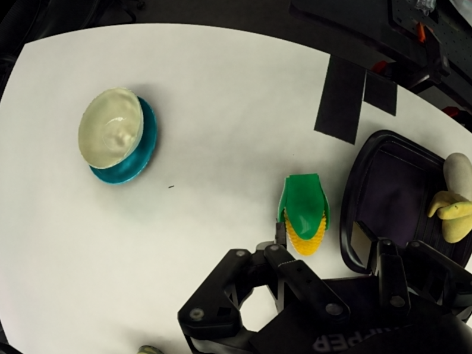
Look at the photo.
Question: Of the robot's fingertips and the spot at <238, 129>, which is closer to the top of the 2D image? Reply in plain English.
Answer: The spot at <238, 129> is nearer the top of the 2D image than the robot's fingertips.

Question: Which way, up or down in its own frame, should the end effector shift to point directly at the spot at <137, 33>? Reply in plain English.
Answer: To aim directly at the spot at <137, 33>, the end effector must shift, in its own frame, up.

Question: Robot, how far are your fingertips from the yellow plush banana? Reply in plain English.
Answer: About 0.172 m.

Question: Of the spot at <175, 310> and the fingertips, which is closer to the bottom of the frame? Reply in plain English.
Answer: The spot at <175, 310> is closer to the bottom edge than the fingertips.

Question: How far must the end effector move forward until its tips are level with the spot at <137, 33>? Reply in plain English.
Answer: 0.087 m from the fingertips.

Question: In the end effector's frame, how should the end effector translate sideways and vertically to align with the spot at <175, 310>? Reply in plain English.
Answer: It's 0.147 m left and 0.113 m down in the gripper's frame.

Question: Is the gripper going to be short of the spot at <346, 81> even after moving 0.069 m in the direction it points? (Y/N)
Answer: Y

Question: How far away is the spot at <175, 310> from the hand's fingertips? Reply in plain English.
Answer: 0.186 m from the fingertips.

